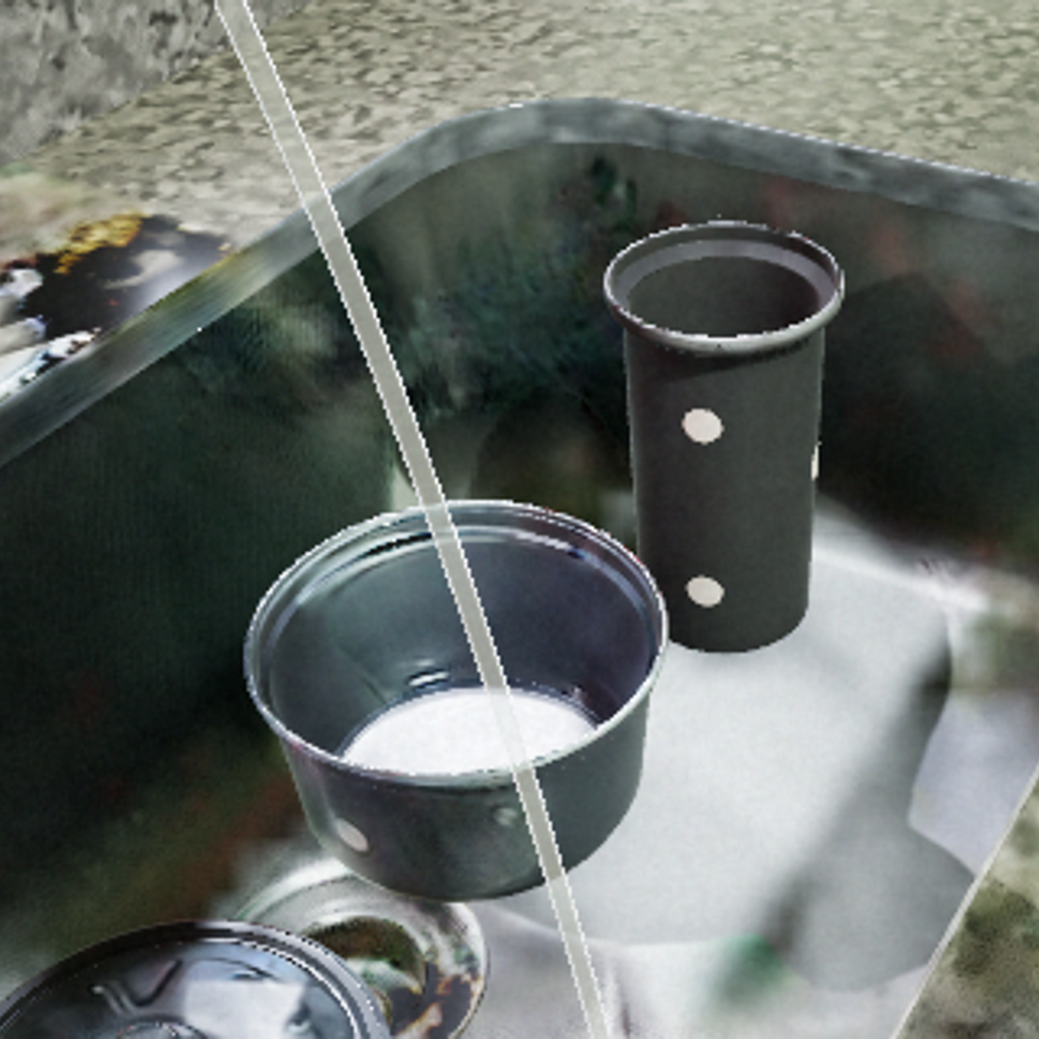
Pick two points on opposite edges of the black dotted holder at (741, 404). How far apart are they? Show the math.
Physical size ≈ 15.7 cm
Opposite edges: (724, 224), (724, 652)
Size in the image = 652 - 224 = 428 px
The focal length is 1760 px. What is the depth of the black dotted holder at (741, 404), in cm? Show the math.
Depth = focal length * physical size / size in the image = 1760 * 15.7 / 428 = 64.6 cm
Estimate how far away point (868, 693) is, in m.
0.645
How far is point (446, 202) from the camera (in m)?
0.667
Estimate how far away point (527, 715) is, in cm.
63.7
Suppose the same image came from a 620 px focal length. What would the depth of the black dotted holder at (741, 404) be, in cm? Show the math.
Depth = focal length * physical size / size in the image = 620 * 15.7 / 428 = 22.7 cm
